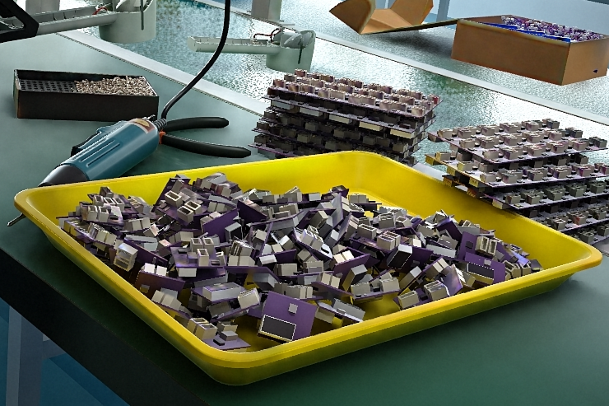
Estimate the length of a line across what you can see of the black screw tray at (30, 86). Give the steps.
Physical size ≈ 13.7 cm
Edges: (13, 93), (158, 101)
Size in the image = √((158 - 13)² + (101 - 93)²) = 145 px
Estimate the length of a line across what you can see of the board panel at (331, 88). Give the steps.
Physical size ≈ 14.6 cm
Edges: (275, 78), (433, 108)
Size in the image = √((433 - 275)² + (108 - 78)²) = 161 px
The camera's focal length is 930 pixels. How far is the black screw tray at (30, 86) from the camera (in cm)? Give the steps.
Distance = focal length × physical size / size in the image = 930 × 13.7 / 145 = 87.9 cm
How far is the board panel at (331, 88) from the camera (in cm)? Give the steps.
Distance = focal length × physical size / size in the image = 930 × 14.6 / 161 = 84.3 cm
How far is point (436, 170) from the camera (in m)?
0.886
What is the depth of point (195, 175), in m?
0.699
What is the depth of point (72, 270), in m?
0.581
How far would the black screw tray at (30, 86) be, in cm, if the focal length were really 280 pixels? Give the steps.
Distance = focal length × physical size / size in the image = 280 × 13.7 / 145 = 26.5 cm
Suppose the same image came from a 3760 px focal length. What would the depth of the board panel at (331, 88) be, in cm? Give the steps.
Distance = focal length × physical size / size in the image = 3760 × 14.6 / 161 = 341.0 cm
